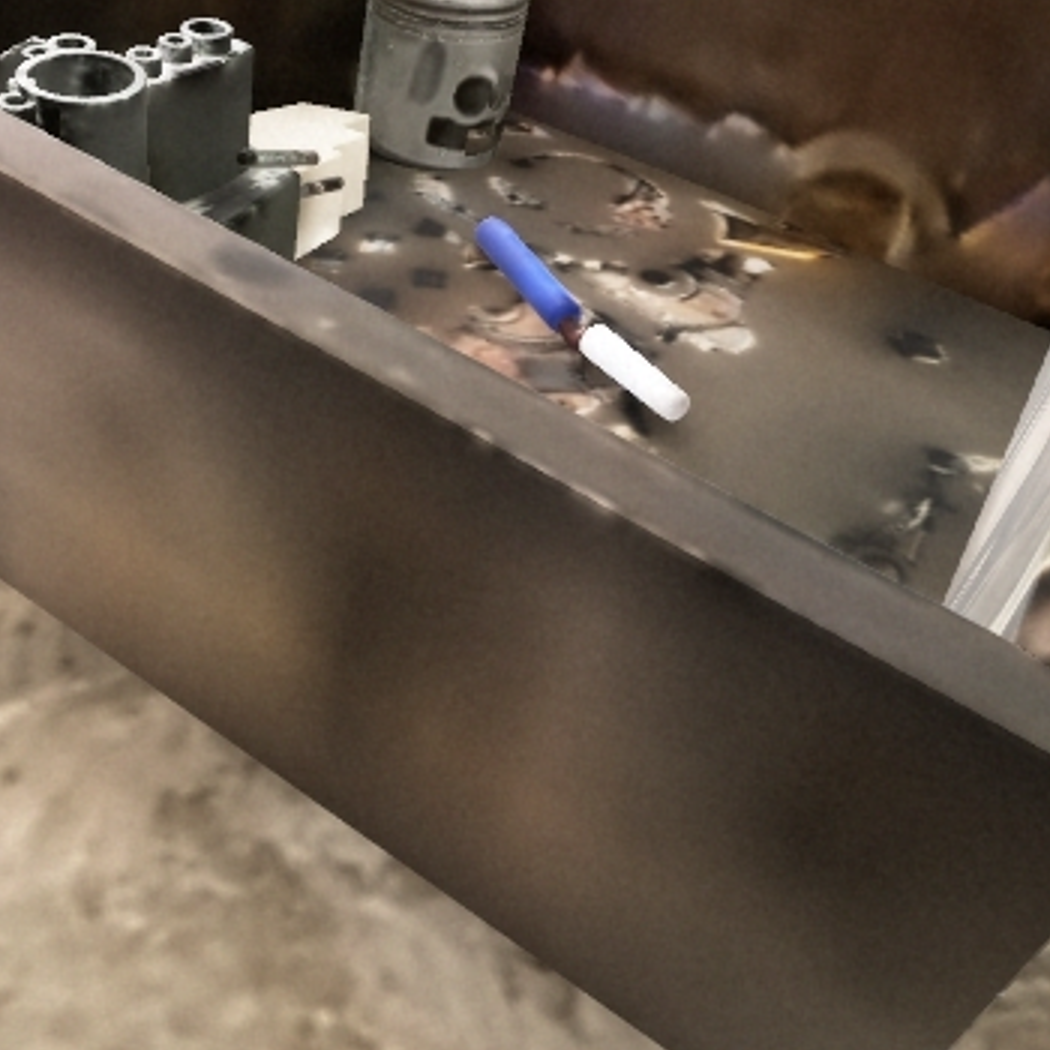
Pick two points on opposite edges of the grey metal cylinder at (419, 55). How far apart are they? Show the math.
True span ≈ 5.0 cm
Edges: (363, 46), (515, 71)
Apparent span = √((515 - 363)² + (71 - 46)²) = 154 px
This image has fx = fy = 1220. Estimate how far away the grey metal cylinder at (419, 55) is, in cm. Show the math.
Depth = focal length · true span / apparent span = 1220 · 5.0 / 154 = 39.6 cm
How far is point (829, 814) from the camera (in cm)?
15.2
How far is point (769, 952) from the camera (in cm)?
17.0
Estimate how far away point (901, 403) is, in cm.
32.6
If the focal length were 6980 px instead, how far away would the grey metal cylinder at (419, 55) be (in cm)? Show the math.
Depth = focal length · true span / apparent span = 6980 · 5.0 / 154 = 226.6 cm
